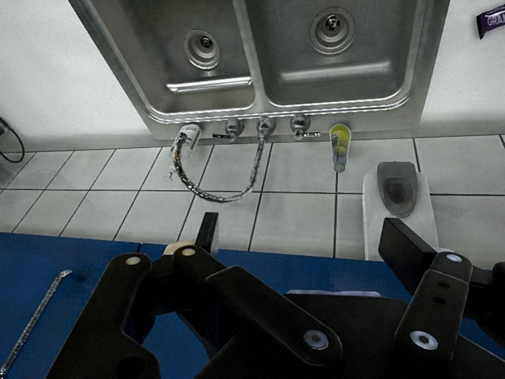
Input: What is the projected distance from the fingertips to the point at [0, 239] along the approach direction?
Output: 216 mm.
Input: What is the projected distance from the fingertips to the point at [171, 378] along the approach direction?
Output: 33 mm.
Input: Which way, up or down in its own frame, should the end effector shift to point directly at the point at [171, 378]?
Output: Down.
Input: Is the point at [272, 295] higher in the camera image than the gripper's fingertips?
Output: No.
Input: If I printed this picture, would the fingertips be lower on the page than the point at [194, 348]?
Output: No.
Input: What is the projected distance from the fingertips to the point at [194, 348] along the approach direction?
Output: 49 mm.
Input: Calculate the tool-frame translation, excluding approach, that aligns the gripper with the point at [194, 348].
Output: 74 mm left, then 144 mm down.
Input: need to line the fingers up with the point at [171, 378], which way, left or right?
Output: Left.
